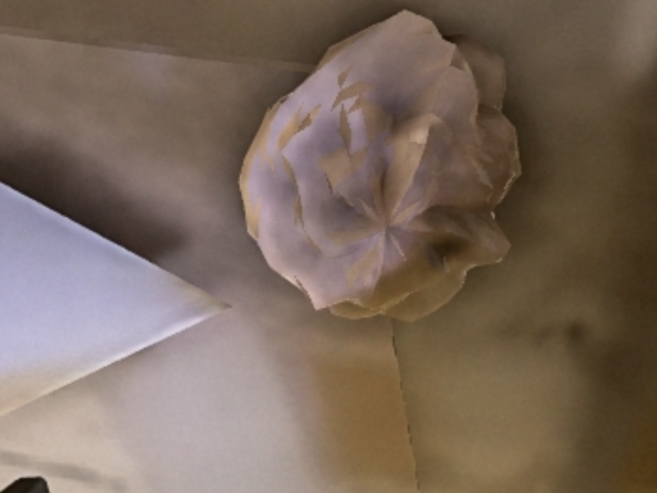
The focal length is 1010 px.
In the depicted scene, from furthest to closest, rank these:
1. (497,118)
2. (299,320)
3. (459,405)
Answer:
1. (459,405)
2. (299,320)
3. (497,118)

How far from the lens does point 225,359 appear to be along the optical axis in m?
0.23

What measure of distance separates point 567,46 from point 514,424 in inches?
4.02

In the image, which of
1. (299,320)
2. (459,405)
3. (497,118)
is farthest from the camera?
(459,405)

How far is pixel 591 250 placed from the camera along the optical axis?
0.693 feet

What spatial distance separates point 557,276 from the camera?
8.50 inches

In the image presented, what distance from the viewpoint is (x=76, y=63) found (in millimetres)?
181

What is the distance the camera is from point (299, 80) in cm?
18.3

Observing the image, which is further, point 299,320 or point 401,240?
point 299,320

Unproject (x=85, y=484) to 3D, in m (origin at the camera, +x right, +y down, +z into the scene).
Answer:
(-0.061, 0.060, 0.258)

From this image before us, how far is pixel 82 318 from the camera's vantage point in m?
0.19

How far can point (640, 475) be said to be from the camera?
25.7cm

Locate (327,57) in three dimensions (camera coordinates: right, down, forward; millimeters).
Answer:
(0, -33, 174)

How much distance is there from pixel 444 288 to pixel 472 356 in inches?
1.34

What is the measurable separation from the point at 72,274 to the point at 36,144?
0.089 feet

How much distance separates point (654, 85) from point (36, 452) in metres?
0.17

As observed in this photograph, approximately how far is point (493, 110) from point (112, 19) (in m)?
0.07

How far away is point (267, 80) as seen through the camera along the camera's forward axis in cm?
18.3

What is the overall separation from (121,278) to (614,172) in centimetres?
9.7

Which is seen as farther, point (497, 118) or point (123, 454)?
point (123, 454)

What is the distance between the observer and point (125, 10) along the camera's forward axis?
0.582 feet

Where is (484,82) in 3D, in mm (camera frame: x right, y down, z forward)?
(28, -30, 182)

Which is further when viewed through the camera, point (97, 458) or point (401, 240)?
point (97, 458)
